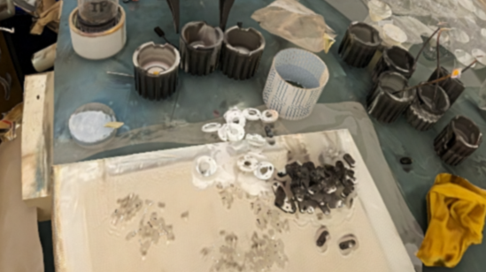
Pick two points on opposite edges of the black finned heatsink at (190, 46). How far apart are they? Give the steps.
Real size ≈ 7.4 cm
Edge pixels: (187, 24), (195, 74)
Size in pixels = sqrt((195 - 187)^2 + (74 - 24)^2) = 51 px
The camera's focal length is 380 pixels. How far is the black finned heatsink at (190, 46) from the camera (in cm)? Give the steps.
Distance from the camera = focal length * real size / size in pixels = 380 * 7.4 / 51 = 55.1 cm
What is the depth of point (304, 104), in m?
0.505
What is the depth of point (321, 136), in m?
0.504
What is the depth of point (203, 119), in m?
0.496
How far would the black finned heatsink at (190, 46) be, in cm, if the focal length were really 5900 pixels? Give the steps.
Distance from the camera = focal length * real size / size in pixels = 5900 * 7.4 / 51 = 856.1 cm
